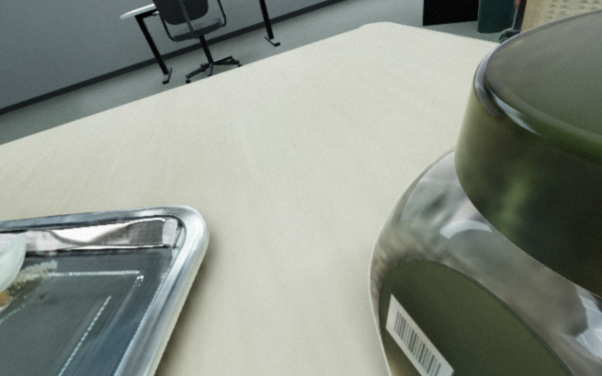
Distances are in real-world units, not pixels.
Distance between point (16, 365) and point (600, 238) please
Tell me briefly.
The distance of point (16, 365) from point (600, 238) is about 0.212 m.
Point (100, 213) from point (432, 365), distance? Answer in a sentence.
In the real scene, point (100, 213) and point (432, 365) are separated by 0.207 m, point to point.
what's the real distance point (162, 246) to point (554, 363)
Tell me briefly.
The Euclidean distance from point (162, 246) to point (554, 363) measures 0.177 m.
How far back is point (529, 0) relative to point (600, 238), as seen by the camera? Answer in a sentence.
From the viewpoint, point (529, 0) is farther than point (600, 238) by approximately 0.734 m.
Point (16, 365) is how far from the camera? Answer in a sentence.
Relative to the camera, point (16, 365) sits at a depth of 0.132 m.
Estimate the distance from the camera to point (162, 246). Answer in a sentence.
From where the picture was taken, point (162, 246) is about 0.172 m away.
